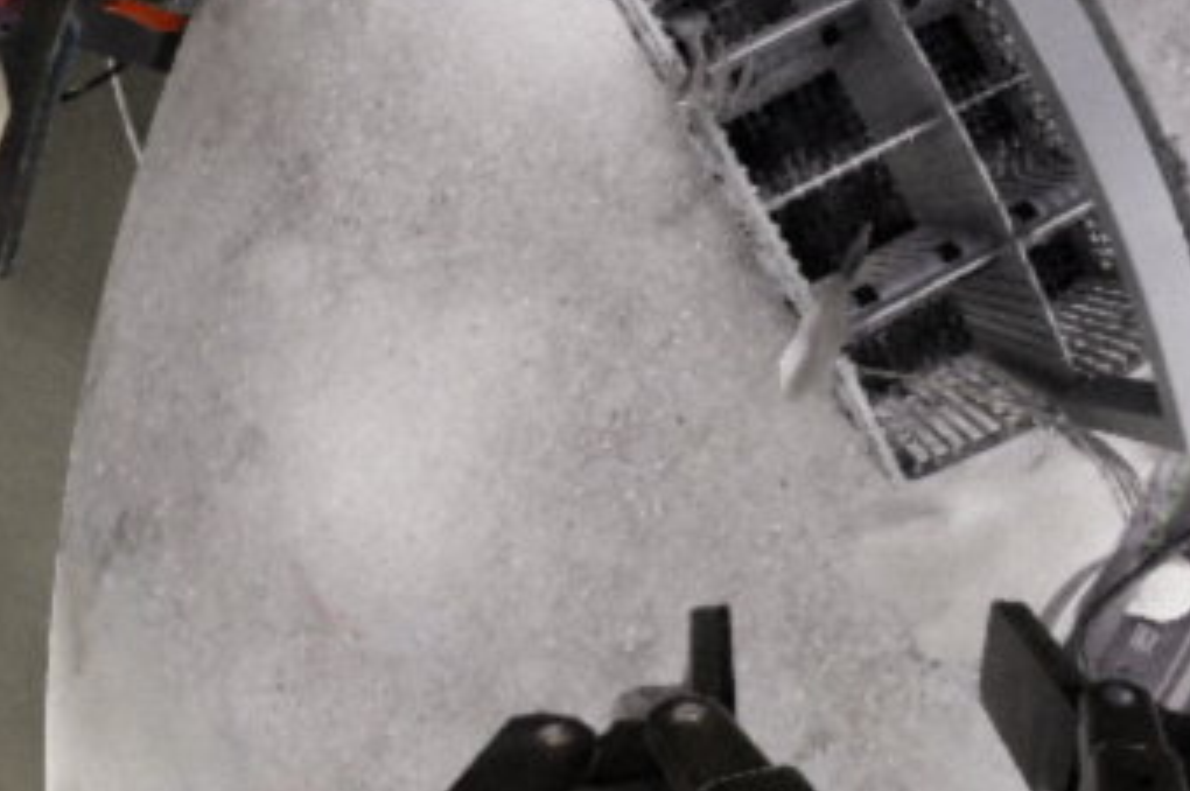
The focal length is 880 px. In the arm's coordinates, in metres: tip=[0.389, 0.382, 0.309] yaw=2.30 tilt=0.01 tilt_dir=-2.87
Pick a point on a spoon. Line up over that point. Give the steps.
Spoon: pixel (799, 369)
Spot straight below the gripper: (760, 404)
Gap right in the picture ≈ -0.003 m
Gap up in the picture ≈ 0.042 m
Picture right, in the arm's axes = (cos(yaw), sin(yaw)) = (cos(2.30), sin(2.30)) = (-0.666, 0.746)
Picture up, in the arm's axes = (-sin(yaw), cos(yaw)) = (-0.746, -0.666)
Move = gap right * picture right + gap up * picture up = -0.003 * (-0.666, 0.746) + 0.042 * (-0.746, -0.666) = (-0.029, -0.030) m
Goal = tip + move = (0.389, 0.382) + (-0.029, -0.030) = (0.360, 0.352) m
Length of the move = sqrt((-0.029)^2 + (-0.030)^2) = 0.042 m
Lined up to begin with (within 0.02 m)? 0.042 >= 0.02, so no
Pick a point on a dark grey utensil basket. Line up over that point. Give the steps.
Dark grey utensil basket: pixel (1093, 75)
Spot straight below the gripper: (760, 404)
Gap right in the picture ≈ 0.057 m
Gap up in the picture ≈ 0.118 m
Picture right, in the arm's axes = (cos(yaw), sin(yaw)) = (cos(2.30), sin(2.30)) = (-0.666, 0.746)
Picture up, in the arm's axes = (-sin(yaw), cos(yaw)) = (-0.746, -0.666)
Move = gap right * picture right + gap up * picture up = 0.057 * (-0.666, 0.746) + 0.118 * (-0.746, -0.666) = (-0.126, -0.036) m
Goal = tip + move = (0.389, 0.382) + (-0.126, -0.036) = (0.263, 0.346) m
Length of the move = sqrt((-0.126)^2 + (-0.036)^2) = 0.131 m
Lined up to begin with (within 0.02 m)? 0.131 >= 0.02, so no
